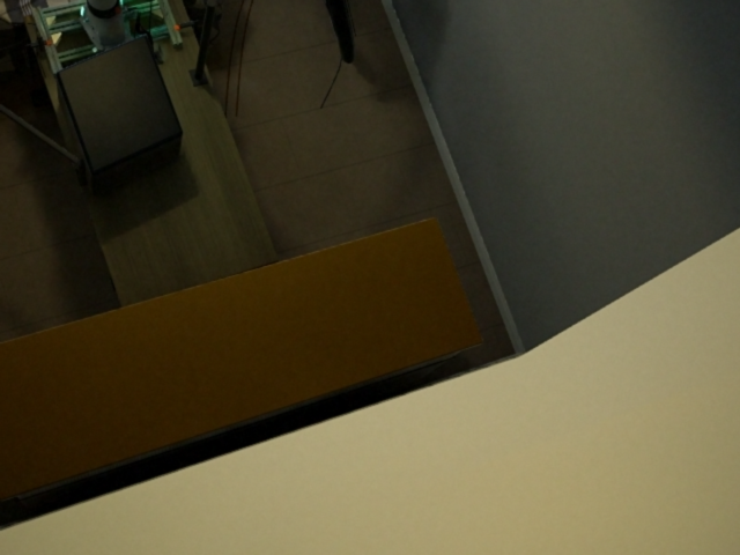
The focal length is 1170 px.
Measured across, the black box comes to 0.39 m.
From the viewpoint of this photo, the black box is 4.17 m away.
